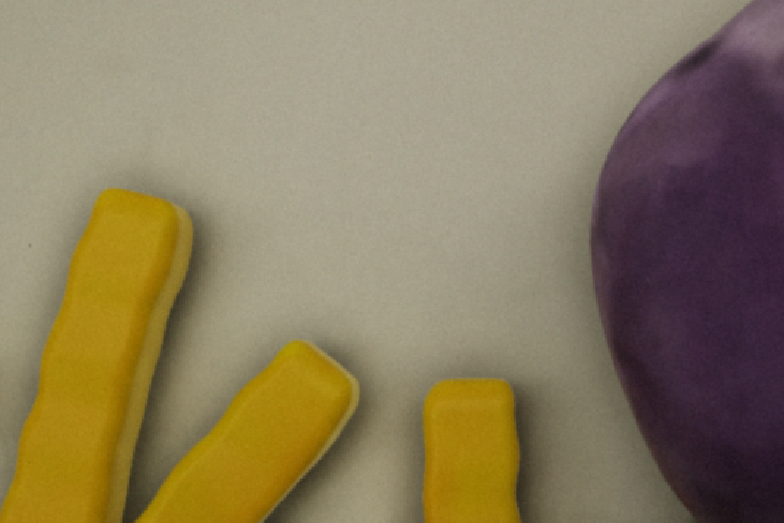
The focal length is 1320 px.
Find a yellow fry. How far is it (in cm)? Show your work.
Position in the image: (254, 456)
Edge pixels: (215, 425), (291, 489)
Apparent size = √((291 - 215)² + (489 - 425)²) = 99 px
Physical size ≈ 1.2 cm
Depth = focal length · physical size / apparent size = 1320 · 1.2 / 99 = 16.0 cm
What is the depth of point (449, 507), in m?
0.163
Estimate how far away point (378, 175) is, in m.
0.180
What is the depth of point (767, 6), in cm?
14.7
